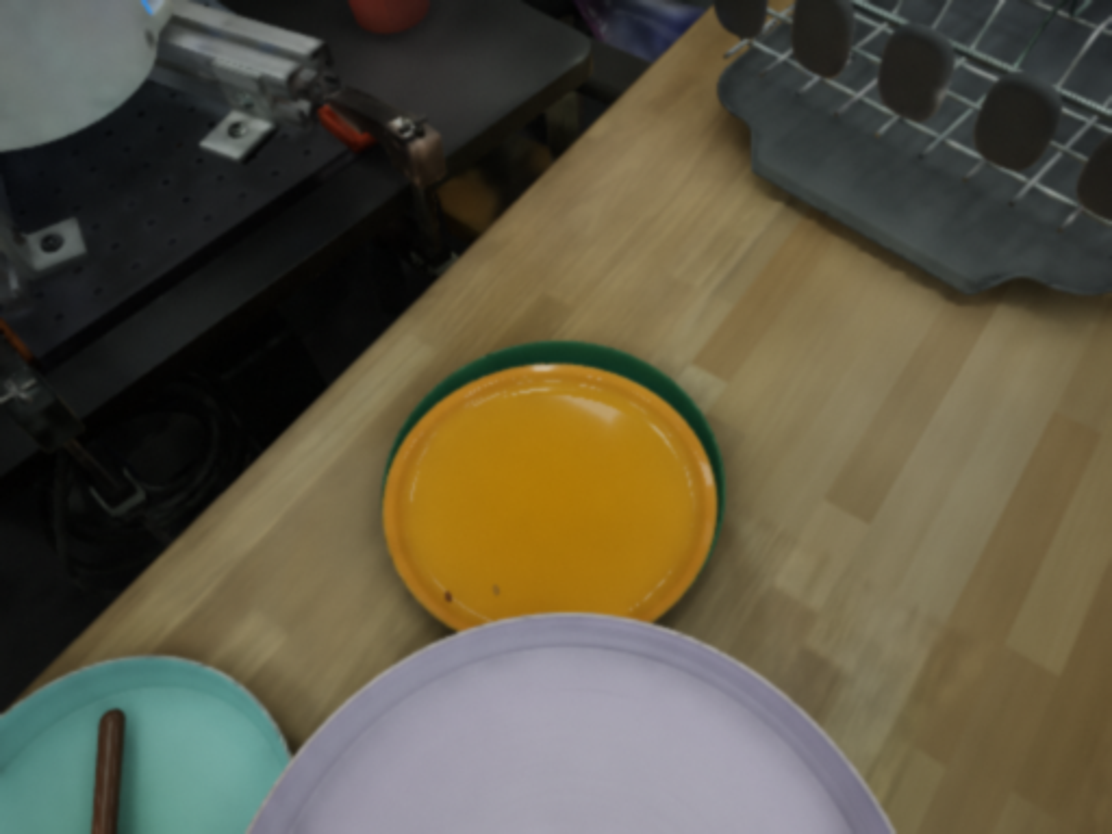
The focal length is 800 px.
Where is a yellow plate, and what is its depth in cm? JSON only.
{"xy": [570, 441], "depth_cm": 45.6}
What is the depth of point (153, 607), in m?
0.432
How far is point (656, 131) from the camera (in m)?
0.597
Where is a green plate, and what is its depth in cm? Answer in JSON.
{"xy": [476, 370], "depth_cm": 47.7}
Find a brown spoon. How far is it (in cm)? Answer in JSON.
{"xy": [107, 815], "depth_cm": 36.6}
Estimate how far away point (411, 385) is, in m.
0.495
